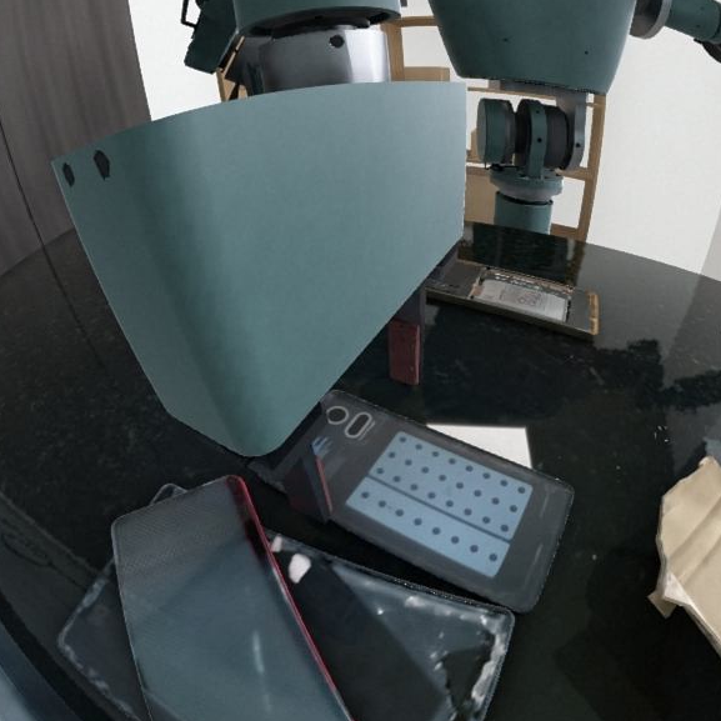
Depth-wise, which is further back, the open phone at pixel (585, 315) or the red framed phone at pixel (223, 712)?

the open phone

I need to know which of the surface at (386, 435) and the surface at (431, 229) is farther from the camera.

the surface at (386, 435)

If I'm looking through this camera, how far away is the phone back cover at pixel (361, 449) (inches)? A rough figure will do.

9 inches

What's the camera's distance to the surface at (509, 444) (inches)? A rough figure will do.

8 inches

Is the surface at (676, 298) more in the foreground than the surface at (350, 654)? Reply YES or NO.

NO

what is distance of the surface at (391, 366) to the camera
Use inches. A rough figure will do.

9 inches

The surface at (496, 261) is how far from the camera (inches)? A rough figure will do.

15 inches

